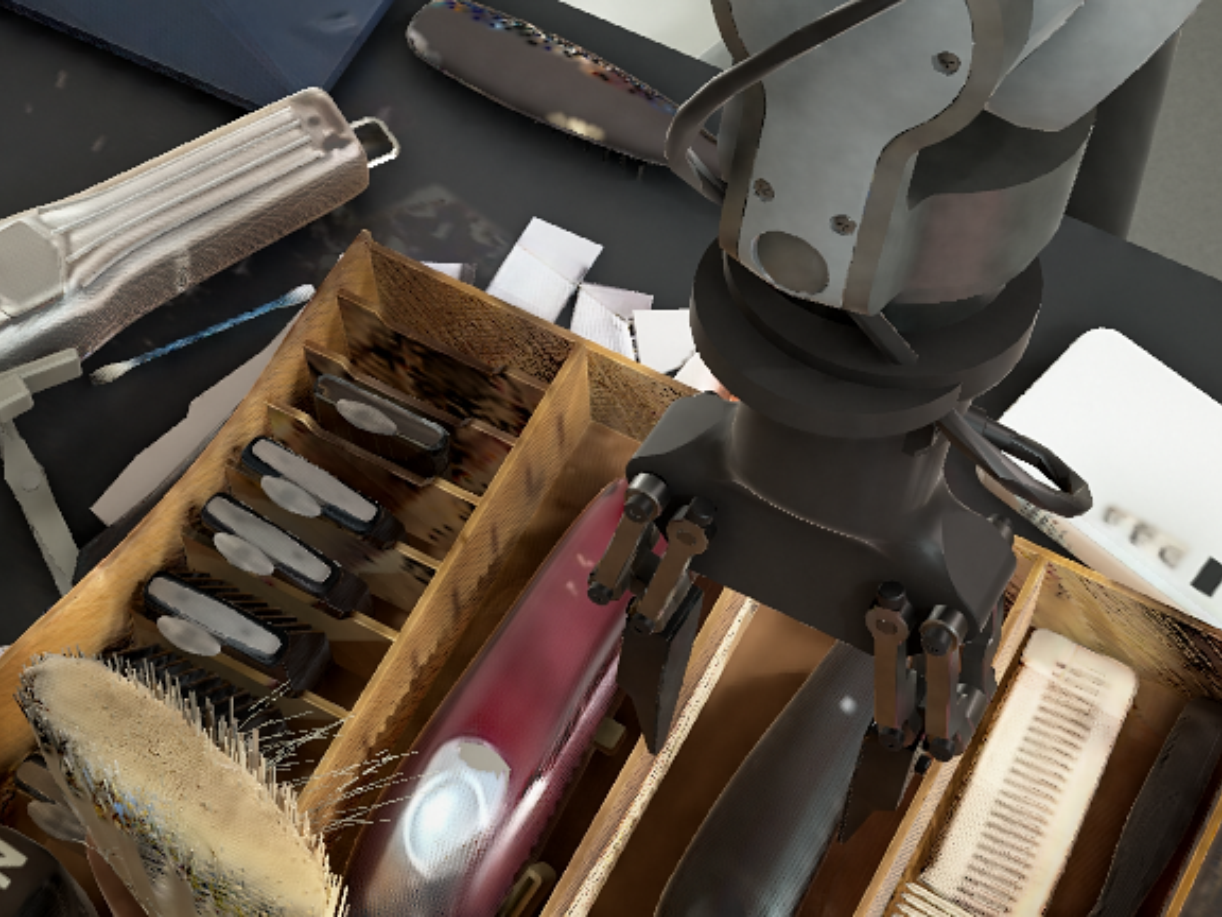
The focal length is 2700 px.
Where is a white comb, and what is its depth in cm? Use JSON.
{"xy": [991, 818], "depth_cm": 81.5}
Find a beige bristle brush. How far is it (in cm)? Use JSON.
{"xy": [153, 811], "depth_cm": 62.8}
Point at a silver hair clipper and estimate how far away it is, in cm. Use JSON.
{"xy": [56, 310], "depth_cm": 87.3}
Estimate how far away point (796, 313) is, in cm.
56.8
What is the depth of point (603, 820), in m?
0.775
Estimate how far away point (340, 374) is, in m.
0.856
